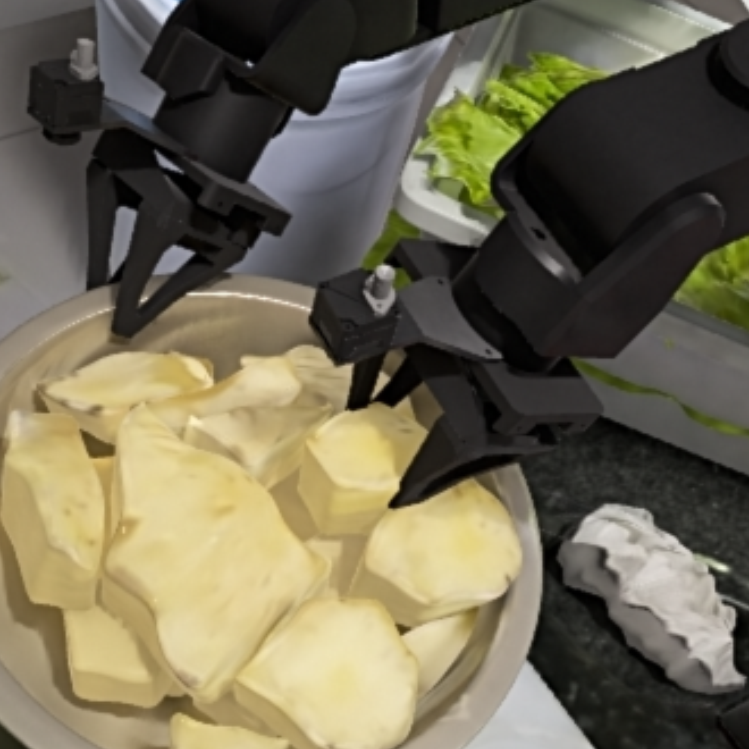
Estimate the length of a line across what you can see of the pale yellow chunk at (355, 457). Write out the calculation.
Real size ≈ 7.0 cm
Edges: (316, 526), (385, 405)
Size in pixels = √((385 - 316)² + (526 - 405)²) = 139 px
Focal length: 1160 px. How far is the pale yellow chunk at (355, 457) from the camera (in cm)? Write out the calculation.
Distance = focal length · real size / size in pixels = 1160 · 7.0 / 139 = 58.4 cm
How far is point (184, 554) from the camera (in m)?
0.523
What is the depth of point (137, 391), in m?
0.591
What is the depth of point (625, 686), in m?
0.676
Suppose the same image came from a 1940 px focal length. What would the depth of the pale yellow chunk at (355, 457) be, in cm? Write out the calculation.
Distance = focal length · real size / size in pixels = 1940 · 7.0 / 139 = 97.7 cm
